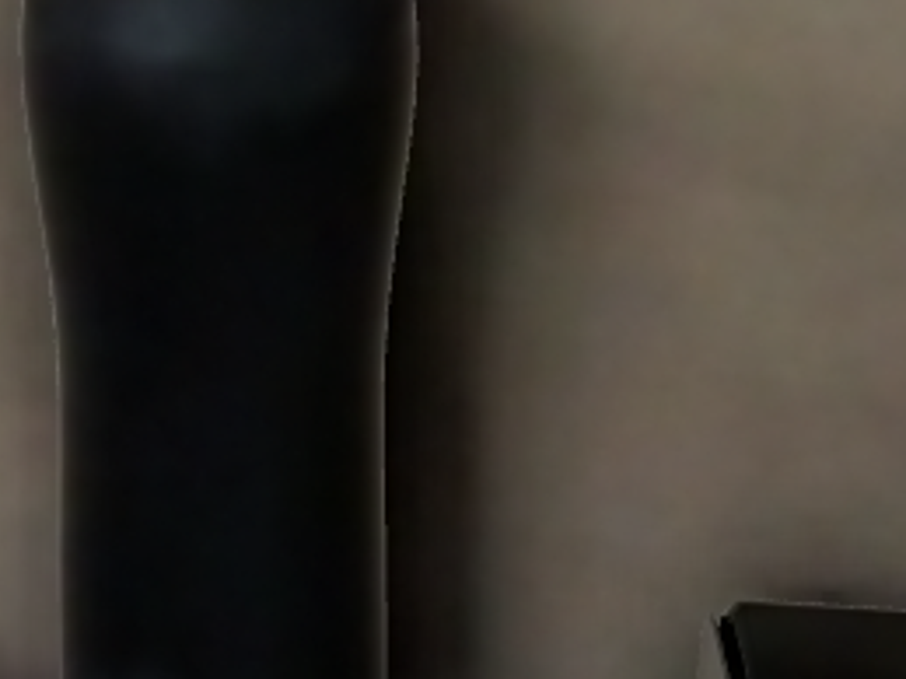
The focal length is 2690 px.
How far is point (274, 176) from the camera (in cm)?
7.5
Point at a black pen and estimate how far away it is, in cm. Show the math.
Location: (246, 295)
Opposite edges: (38, 203), (401, 203)
Span in pixels = 401 − 38 = 363 px
Real span ≈ 1.1 cm
Distance = focal length × real span ÷ span in pixels = 2690 × 1.1 ÷ 363 = 8.2 cm
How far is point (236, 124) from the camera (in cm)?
7.4
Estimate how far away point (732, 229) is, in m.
0.088
